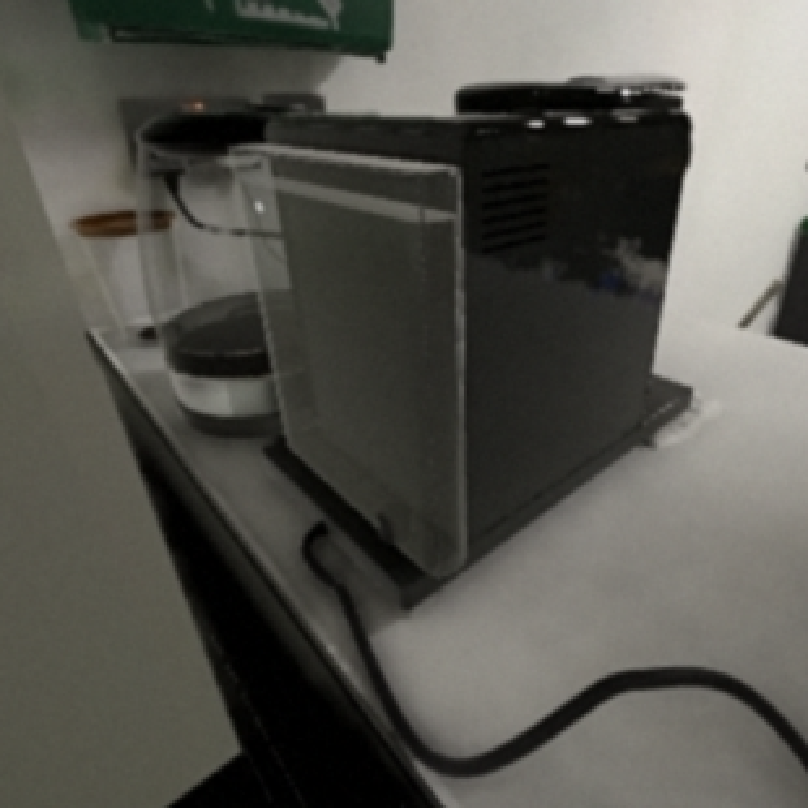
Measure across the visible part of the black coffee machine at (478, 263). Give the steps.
Actual size ≈ 25.2 cm
Endpoints: (478, 84), (478, 559)
Apparent size = 559 - 84 = 475 px
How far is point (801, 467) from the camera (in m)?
0.400
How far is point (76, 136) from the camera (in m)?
0.571
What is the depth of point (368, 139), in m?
0.243
